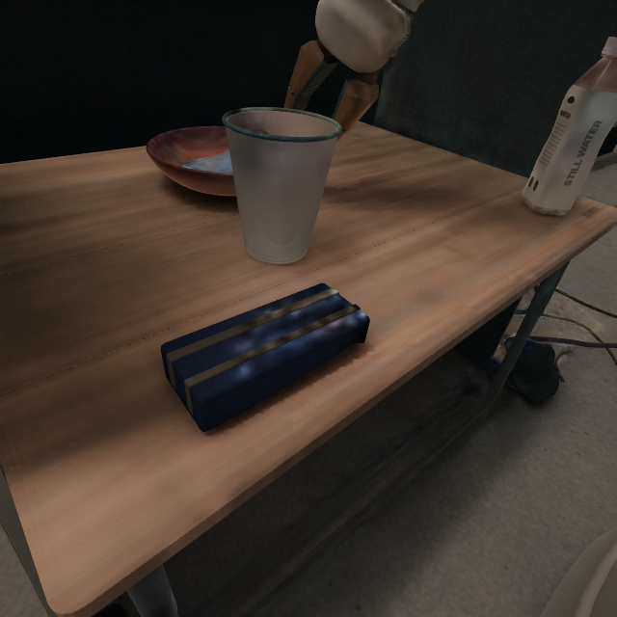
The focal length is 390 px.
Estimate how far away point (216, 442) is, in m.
0.234
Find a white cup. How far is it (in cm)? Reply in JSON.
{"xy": [299, 147], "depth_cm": 31.4}
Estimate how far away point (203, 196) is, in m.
0.512
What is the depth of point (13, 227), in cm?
40.7
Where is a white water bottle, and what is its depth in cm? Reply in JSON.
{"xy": [574, 162], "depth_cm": 52.3}
